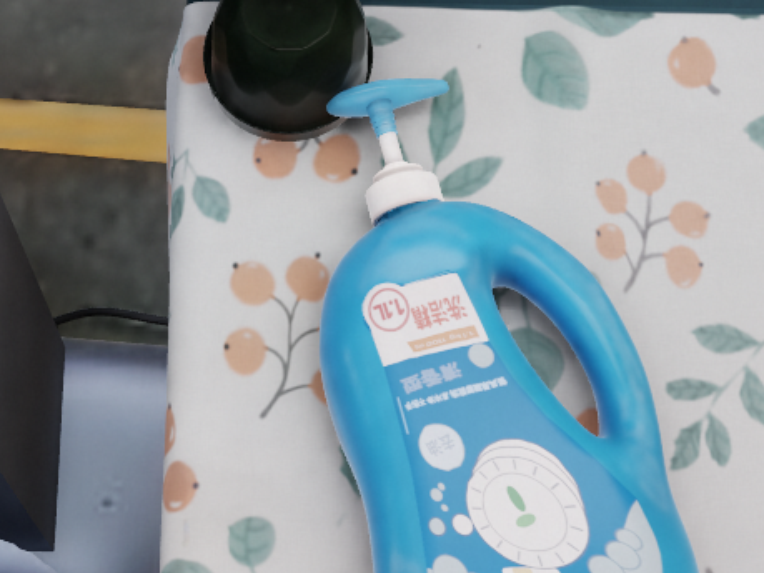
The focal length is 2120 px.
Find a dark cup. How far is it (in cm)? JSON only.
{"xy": [313, 35], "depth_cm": 98.9}
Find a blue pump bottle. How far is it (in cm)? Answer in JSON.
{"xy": [533, 572], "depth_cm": 89.3}
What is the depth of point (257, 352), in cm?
100.3
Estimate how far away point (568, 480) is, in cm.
90.8
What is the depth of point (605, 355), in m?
0.94
